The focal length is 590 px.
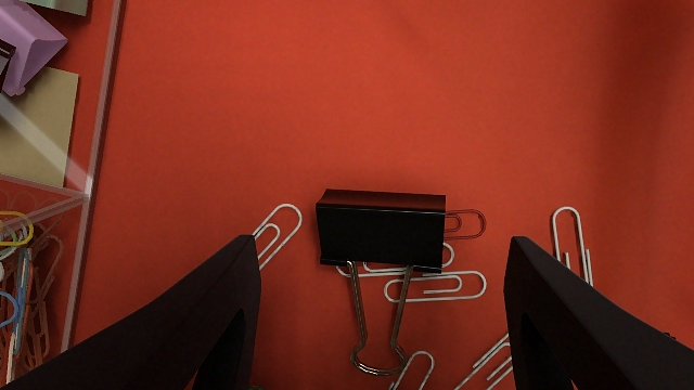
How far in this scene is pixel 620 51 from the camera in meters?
0.14

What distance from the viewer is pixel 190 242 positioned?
16.2 cm

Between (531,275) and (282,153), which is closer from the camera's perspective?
(531,275)

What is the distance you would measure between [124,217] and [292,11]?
0.235 ft

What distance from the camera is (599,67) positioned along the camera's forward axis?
0.14 meters

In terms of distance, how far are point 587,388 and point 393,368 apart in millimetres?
92

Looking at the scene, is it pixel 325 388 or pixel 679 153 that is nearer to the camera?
pixel 679 153

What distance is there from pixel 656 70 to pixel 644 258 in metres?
0.05

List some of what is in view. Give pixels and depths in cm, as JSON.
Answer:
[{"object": "white paper clip", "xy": [418, 278], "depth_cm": 15.8}, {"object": "black binder clip", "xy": [421, 232], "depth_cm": 14.3}]

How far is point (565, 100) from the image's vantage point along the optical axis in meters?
0.15

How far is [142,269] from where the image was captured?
0.16 m

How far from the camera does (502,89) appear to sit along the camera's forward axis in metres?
0.15

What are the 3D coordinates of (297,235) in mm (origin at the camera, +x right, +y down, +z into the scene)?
(-13, 11, 160)

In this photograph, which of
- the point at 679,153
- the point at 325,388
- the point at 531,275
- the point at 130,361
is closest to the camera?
the point at 130,361

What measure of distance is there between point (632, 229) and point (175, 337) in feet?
0.41

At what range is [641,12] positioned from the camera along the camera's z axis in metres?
0.13

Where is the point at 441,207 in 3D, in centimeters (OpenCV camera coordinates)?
(2.3, 0.3, 14.2)

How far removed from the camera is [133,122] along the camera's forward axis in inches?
6.17
